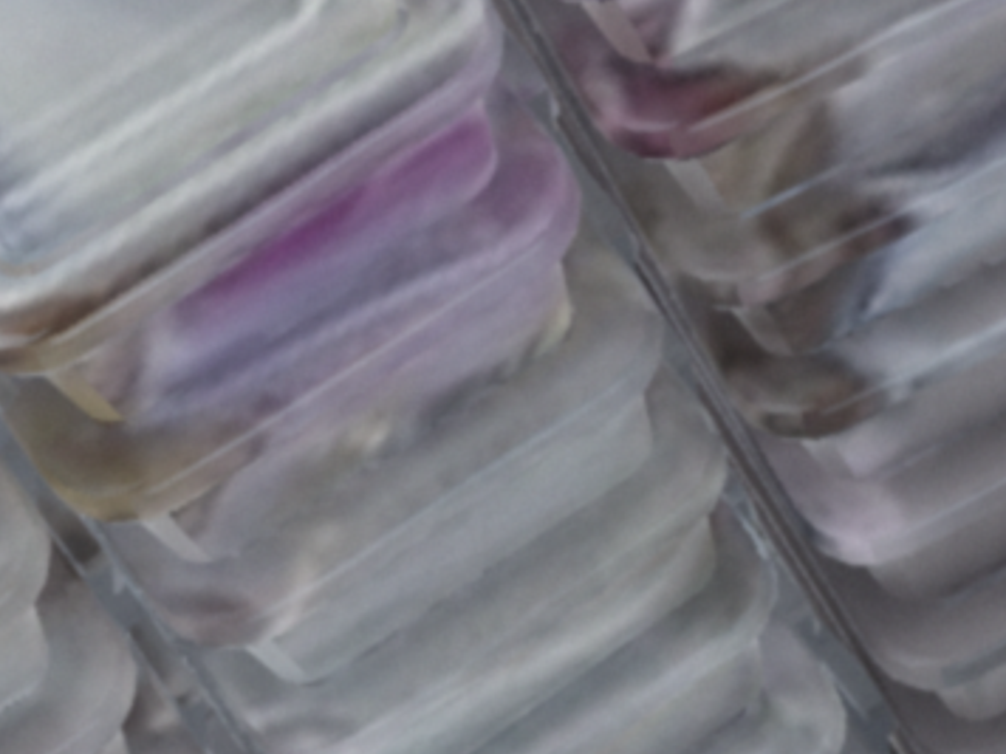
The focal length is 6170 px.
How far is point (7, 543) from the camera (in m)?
0.684
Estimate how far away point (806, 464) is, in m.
0.783
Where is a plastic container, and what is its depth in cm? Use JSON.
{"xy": [227, 430], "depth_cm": 68.9}
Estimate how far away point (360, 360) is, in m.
0.692
